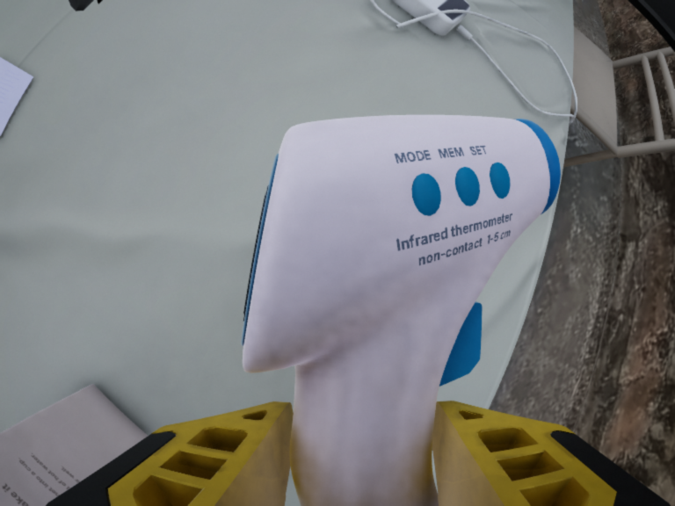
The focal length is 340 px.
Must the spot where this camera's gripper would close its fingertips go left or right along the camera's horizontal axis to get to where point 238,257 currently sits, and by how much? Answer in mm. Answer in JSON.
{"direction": "left", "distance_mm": 75}

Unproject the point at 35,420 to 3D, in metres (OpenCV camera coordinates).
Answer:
(-0.144, 0.080, 0.099)

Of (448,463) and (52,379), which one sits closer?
(448,463)

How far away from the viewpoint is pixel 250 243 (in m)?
0.228

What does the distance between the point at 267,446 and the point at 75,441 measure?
5.35 inches

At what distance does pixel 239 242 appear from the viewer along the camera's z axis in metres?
0.226

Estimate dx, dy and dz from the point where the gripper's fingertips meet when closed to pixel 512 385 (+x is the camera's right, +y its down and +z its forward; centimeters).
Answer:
(45.8, 30.4, 67.4)

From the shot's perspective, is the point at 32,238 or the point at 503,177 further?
the point at 32,238

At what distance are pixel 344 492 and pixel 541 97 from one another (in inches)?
18.56

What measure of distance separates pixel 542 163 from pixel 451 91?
11.11 inches

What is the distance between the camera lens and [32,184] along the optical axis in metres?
0.185

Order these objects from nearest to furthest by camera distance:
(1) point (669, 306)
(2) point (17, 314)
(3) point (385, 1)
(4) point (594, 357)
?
(2) point (17, 314)
(3) point (385, 1)
(1) point (669, 306)
(4) point (594, 357)

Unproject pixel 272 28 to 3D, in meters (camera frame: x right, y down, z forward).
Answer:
(-0.061, -0.208, 0.259)

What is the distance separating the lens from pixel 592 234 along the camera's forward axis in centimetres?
93.5

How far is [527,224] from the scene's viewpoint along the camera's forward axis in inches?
2.84

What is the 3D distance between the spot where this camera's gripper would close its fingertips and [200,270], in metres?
0.165

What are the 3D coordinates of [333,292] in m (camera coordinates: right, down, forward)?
(-0.001, 0.007, 0.054)

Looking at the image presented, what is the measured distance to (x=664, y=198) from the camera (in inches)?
29.37

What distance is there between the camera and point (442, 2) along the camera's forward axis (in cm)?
29.3

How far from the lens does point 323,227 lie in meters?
0.052

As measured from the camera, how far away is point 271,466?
2.65 inches

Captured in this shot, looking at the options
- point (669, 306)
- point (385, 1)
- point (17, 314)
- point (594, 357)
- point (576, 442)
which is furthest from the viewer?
point (594, 357)

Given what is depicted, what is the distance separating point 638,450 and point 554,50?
36.92 inches

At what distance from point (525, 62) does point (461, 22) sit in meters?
0.106

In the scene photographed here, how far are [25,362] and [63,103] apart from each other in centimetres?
21.3

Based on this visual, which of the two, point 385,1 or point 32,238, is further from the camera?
point 385,1

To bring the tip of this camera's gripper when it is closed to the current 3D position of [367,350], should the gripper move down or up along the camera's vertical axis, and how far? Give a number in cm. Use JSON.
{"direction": "up", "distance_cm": 2.8}
